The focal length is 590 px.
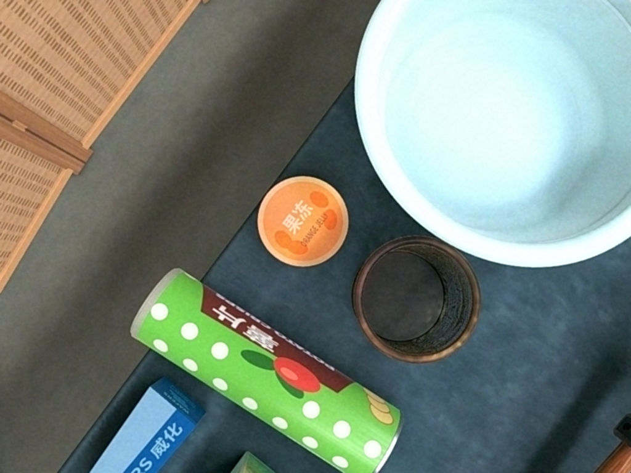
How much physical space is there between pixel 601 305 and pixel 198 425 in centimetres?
38.6

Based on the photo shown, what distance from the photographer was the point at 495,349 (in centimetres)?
54.5

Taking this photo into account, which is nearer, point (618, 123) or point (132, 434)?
point (132, 434)

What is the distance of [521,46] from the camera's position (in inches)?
22.07

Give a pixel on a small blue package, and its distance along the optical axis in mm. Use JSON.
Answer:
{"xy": [141, 429], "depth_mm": 481}

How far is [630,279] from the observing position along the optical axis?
55.3 cm

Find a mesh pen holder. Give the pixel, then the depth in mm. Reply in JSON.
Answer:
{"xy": [408, 289], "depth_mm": 544}

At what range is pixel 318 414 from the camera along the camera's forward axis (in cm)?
46.8

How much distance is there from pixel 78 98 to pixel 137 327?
0.778 m

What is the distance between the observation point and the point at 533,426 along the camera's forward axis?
1.771ft

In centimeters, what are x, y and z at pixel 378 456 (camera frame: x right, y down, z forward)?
(4.9, 17.3, 46.7)

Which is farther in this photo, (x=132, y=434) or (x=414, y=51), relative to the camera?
(x=414, y=51)

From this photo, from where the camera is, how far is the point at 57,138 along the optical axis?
3.663 ft

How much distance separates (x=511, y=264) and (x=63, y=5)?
2.611ft

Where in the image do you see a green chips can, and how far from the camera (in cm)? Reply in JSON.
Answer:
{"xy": [302, 385], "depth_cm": 47.2}

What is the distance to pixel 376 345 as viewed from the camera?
44.2 cm

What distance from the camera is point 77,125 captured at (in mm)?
1172

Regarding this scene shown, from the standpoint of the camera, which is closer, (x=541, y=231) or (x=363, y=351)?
(x=541, y=231)

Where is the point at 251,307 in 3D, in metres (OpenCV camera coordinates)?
(-0.058, 0.065, 0.542)

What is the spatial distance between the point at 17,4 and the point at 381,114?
60.5 cm
